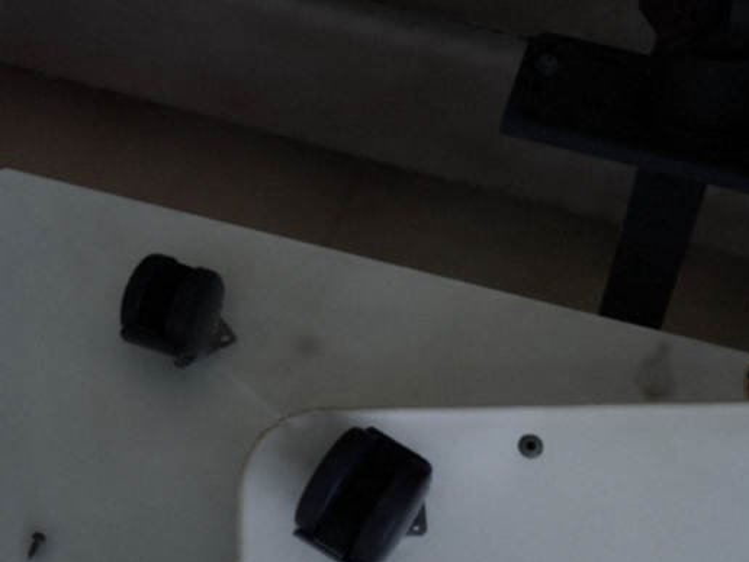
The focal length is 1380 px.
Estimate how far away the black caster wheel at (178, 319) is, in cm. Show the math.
Actual span: about 4.4 cm
Opposite edges: (166, 357), (196, 267)
Span in pixels = sqrt((196 - 166)^2 + (357 - 267)^2) = 95 px
Depth = focal length * actual span / span in pixels = 1380 * 4.4 / 95 = 63.9 cm
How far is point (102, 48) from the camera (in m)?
1.174
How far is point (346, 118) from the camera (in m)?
1.158
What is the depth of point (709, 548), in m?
0.540
